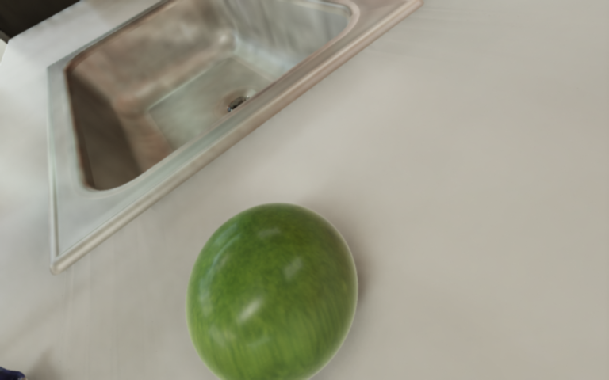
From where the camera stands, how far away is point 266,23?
1.351 feet

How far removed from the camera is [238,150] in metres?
0.187

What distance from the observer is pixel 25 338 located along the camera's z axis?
5.76 inches

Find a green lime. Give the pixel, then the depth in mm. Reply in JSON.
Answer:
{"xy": [302, 288], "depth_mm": 67}

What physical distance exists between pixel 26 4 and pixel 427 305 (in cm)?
117.2

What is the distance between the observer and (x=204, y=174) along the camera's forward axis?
18.2cm

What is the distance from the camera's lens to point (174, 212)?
17.0 cm

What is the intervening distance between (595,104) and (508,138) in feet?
0.151

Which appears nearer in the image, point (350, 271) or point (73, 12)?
point (350, 271)

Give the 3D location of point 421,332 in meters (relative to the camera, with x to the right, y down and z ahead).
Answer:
(0.045, 0.055, 0.098)

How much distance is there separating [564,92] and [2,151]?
527 millimetres

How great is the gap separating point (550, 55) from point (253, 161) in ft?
0.652

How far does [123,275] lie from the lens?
0.500 feet

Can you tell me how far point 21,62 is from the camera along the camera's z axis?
526 millimetres

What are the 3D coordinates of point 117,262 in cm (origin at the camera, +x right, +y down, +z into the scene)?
(-11.7, 4.5, 15.9)

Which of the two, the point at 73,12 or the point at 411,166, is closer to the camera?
the point at 411,166

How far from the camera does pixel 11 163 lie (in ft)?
0.912

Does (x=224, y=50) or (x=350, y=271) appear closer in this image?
(x=350, y=271)
